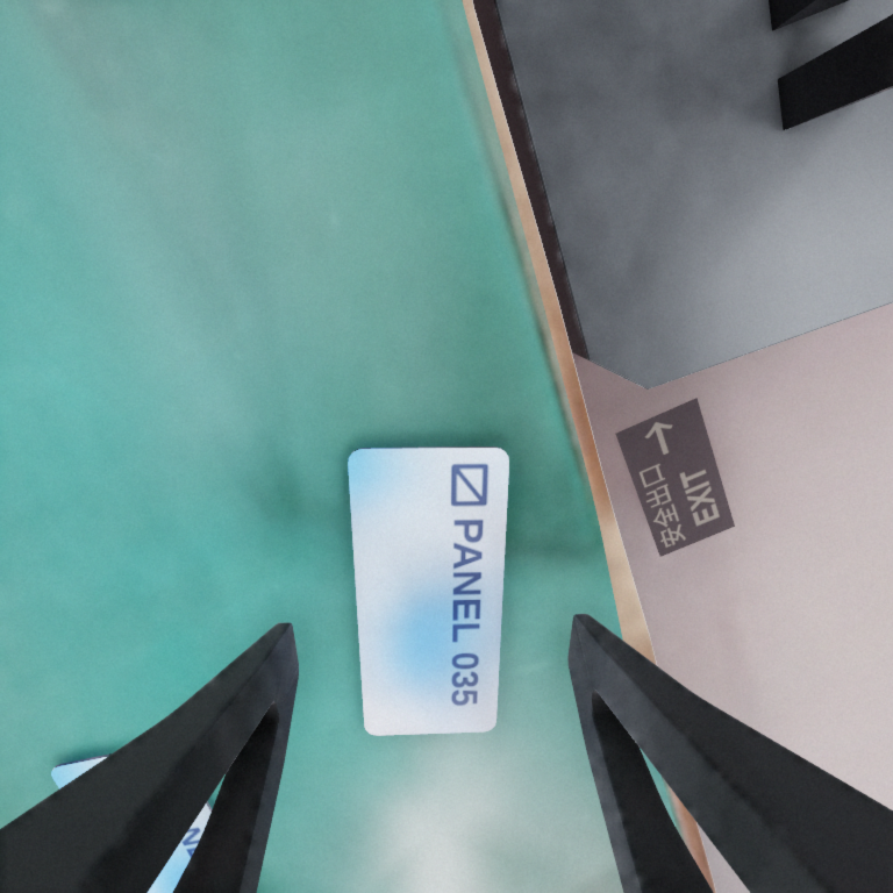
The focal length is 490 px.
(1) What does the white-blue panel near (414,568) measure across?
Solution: 36 mm
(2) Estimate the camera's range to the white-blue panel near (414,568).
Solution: 118 mm
